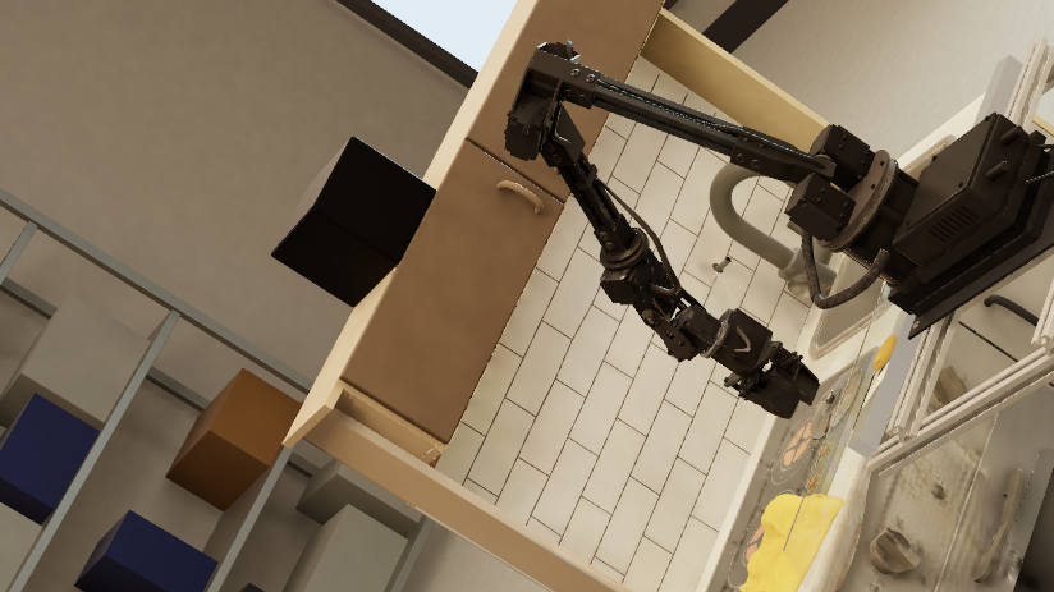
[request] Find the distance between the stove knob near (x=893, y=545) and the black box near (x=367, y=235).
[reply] ~0.6 m.
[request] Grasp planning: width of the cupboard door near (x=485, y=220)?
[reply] ~0.1 m.
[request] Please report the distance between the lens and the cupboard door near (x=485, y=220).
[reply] ~2.4 m.
